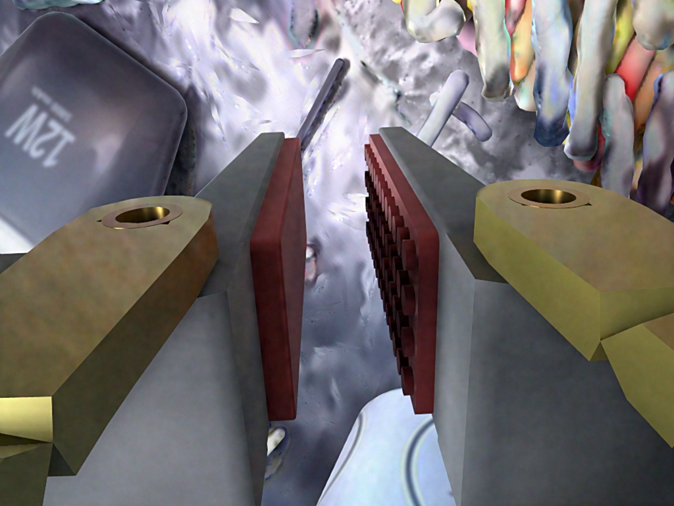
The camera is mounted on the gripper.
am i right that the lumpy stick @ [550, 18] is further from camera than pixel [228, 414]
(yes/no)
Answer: Yes.
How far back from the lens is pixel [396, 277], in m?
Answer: About 0.061 meters.
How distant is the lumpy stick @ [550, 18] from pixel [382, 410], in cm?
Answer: About 17.8 centimeters.
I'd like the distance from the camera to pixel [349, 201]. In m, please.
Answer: About 0.226 meters.
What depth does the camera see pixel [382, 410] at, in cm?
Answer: About 24.7 centimeters.
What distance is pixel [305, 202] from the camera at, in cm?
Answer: About 23.4 centimeters.
